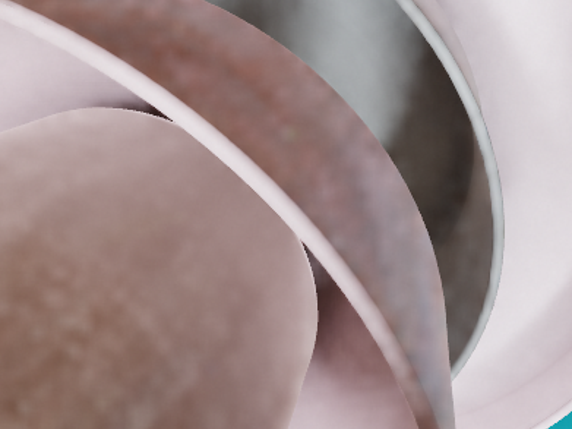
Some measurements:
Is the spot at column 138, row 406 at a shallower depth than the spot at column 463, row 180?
yes

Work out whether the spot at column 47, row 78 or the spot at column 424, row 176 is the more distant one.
the spot at column 424, row 176

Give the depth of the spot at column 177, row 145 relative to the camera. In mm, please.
114 mm

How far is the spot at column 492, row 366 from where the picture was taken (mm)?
208 mm

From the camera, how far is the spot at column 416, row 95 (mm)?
181 mm

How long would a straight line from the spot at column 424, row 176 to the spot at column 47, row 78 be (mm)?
88 mm

